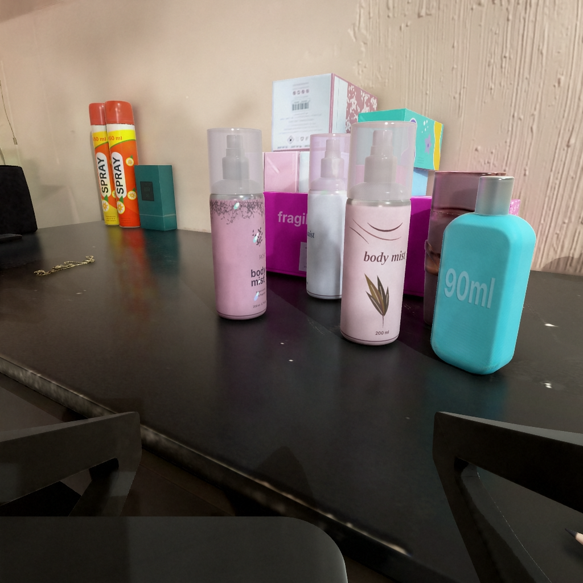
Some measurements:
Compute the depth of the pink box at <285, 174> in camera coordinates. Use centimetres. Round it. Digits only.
52

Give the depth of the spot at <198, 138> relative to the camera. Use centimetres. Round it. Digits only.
83

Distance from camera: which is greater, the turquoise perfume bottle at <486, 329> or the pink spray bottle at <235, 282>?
pink spray bottle

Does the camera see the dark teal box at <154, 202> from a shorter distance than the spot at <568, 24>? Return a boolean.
false

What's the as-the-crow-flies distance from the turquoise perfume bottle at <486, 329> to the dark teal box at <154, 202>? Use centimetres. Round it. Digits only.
80

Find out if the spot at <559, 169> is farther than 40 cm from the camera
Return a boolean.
true

